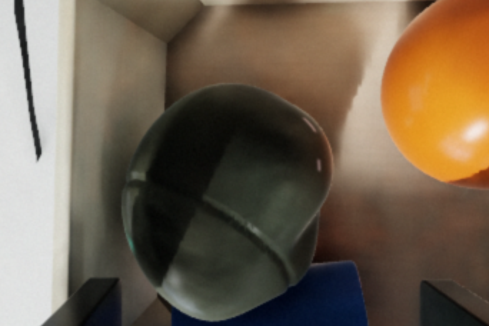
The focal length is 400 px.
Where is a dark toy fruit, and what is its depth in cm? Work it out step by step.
Pixel: (228, 216)
Edges: (194, 317), (251, 85)
Size in pixels = sqrt((251 - 194)^2 + (317 - 85)^2) = 239 px
Actual size: about 6.4 cm
Distance from the camera = focal length * actual size / size in pixels = 400 * 6.4 / 239 = 10.7 cm
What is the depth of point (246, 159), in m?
0.097
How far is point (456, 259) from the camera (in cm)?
13.0
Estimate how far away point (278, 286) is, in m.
0.105
